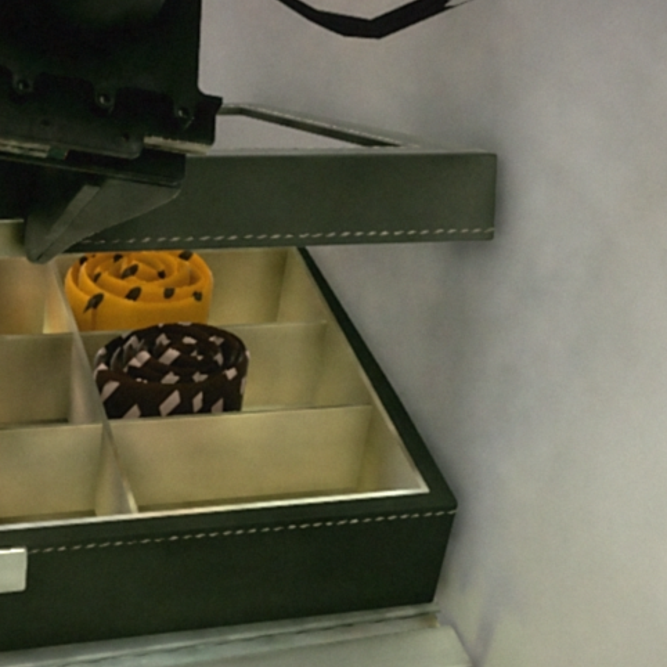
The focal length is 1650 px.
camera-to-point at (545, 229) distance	52.4 cm
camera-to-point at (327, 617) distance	60.5 cm
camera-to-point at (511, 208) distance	54.4 cm
